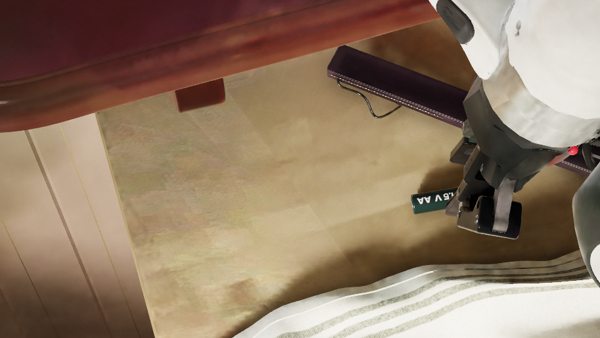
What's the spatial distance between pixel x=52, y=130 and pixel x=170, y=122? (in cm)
20.5
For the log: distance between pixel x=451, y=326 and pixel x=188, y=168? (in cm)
23.4
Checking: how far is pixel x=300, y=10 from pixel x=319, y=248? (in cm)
18.1
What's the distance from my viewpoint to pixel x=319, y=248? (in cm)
109.1
